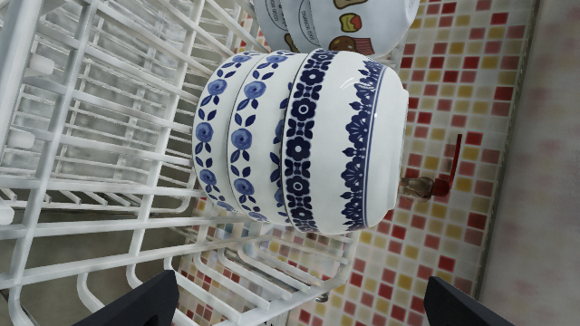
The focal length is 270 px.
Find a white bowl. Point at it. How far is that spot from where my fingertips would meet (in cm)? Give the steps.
Where the fingertips would meet: pixel (299, 285), depth ≈ 10.1 cm
White bowl: pixel (323, 174), depth ≈ 16.2 cm
Ahead = object depth − fingertip depth = 16.2 − 10.1 = 6.1 cm
Right of the fingertips ≈ 1.7 cm
Down from the fingertips ≈ -3.9 cm
Straight-line distance = √(ahead² + right² + down²) = √(6.1² + 1.7² + (-3.9)²) = 7.4 cm
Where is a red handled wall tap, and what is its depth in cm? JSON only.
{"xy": [427, 186], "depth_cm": 39.0}
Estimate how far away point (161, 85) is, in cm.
17.8
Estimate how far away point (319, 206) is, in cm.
17.3
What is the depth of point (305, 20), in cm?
22.1
